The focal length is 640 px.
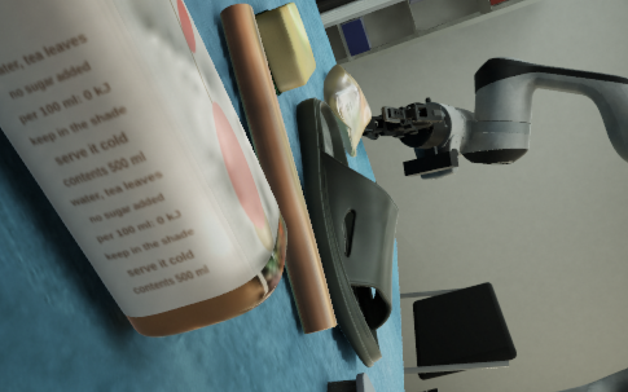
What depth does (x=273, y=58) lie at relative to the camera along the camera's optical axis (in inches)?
21.96

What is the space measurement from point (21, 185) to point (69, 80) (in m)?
0.044

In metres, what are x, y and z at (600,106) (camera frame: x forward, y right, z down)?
(1.000, 0.450, -0.141)

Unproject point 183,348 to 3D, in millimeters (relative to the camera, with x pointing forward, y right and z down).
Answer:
(261, -54, 63)

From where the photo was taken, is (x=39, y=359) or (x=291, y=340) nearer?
(x=39, y=359)

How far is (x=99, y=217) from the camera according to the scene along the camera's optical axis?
0.190 m

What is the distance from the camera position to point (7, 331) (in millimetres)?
169

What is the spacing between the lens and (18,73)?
16.8 cm

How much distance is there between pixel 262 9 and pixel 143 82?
485mm

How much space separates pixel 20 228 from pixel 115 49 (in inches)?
2.45

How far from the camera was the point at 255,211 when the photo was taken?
0.685 feet

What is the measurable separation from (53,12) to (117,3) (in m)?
0.016

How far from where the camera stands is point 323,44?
1.015 m

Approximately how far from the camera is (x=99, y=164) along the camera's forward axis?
180mm

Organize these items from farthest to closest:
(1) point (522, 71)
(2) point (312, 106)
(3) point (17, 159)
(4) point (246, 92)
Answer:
(1) point (522, 71)
(2) point (312, 106)
(4) point (246, 92)
(3) point (17, 159)

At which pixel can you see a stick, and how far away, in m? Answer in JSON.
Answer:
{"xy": [320, 317], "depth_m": 0.420}

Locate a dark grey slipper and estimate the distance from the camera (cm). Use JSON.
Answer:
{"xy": [363, 233], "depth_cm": 54.0}

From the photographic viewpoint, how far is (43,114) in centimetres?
17.3

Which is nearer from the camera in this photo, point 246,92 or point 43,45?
point 43,45
